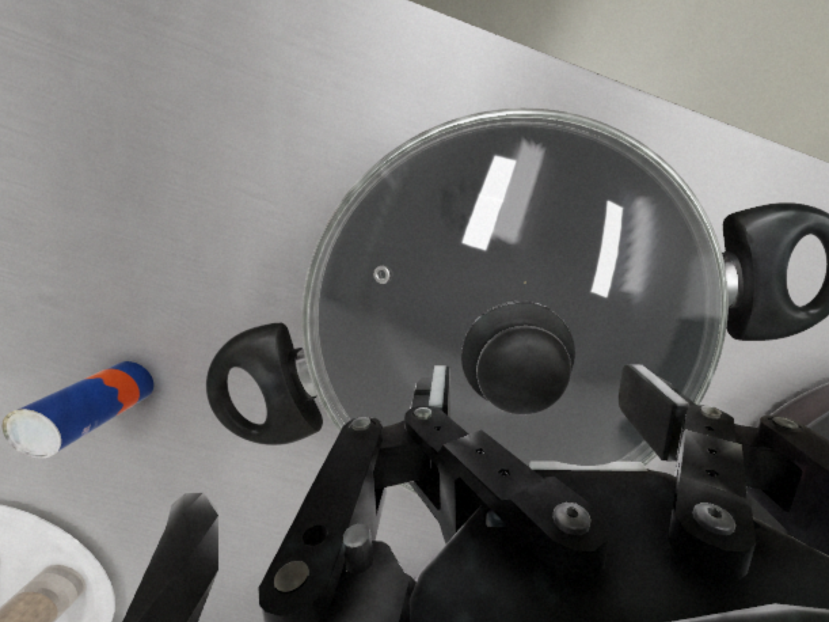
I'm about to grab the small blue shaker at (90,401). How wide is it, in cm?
3.9 cm

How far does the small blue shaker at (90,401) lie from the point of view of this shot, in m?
0.291 m

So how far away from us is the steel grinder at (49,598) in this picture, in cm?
38.8 cm

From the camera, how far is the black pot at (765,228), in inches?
7.9 in

